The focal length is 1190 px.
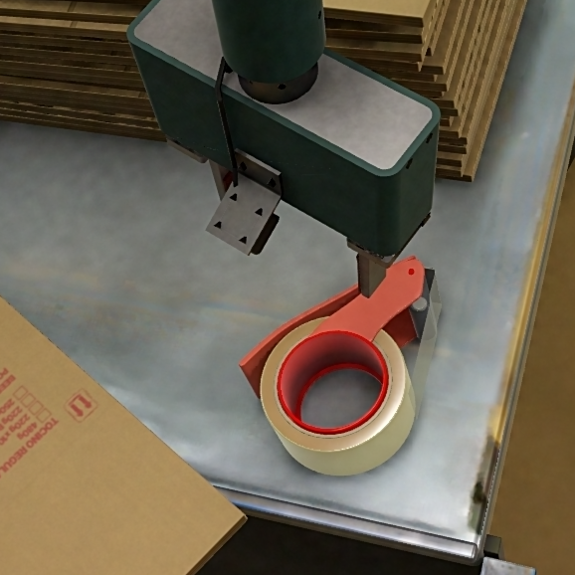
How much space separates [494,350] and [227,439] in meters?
0.198

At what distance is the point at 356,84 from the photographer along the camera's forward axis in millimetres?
549

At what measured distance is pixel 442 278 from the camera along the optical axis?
34.15 inches

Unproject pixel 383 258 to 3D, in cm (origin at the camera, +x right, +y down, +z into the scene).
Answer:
(4.8, -1.4, 59.8)

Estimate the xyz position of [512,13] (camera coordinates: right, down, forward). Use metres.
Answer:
(0.177, -0.215, 0.960)

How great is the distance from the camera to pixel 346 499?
795 millimetres

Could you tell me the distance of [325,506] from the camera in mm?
795

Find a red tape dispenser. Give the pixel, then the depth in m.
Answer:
(393, 313), 0.797 m

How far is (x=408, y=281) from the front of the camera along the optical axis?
0.806 m

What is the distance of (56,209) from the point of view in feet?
3.212

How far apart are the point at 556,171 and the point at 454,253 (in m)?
0.100

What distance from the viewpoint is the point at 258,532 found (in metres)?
0.906

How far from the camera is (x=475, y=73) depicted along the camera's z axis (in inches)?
34.59

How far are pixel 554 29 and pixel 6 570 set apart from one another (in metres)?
0.590
